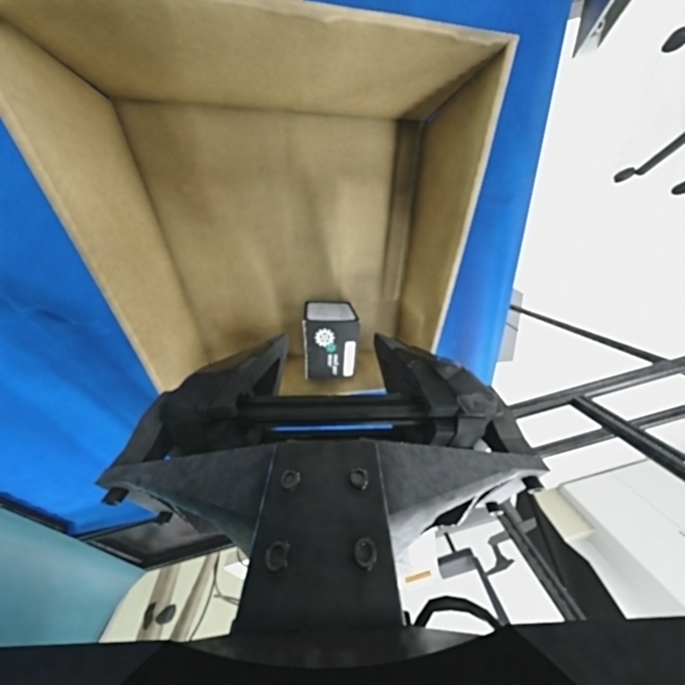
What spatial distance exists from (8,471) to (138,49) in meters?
0.48

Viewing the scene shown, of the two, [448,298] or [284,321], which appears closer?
[448,298]

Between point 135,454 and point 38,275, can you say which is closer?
point 135,454

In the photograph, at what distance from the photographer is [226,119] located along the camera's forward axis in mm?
136

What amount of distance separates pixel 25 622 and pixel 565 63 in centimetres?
185.4

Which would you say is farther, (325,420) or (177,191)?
(177,191)

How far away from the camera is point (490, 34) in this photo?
89 millimetres

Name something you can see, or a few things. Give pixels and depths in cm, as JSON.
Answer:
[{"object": "black box", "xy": [331, 360], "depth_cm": 17.6}]

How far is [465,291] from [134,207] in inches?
11.79

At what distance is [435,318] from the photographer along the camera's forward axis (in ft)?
0.52

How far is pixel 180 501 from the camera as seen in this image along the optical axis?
5.4 cm

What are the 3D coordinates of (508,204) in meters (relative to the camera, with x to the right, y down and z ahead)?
(0.159, -0.132, 0.190)

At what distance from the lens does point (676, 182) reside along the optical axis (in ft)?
3.04

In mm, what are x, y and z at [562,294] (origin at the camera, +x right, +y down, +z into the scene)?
(1262, -274, 1139)

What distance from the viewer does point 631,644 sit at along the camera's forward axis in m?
0.009

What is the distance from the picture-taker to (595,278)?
1.12 metres

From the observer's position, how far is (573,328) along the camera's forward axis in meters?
0.70

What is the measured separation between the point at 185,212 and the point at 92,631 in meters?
0.68
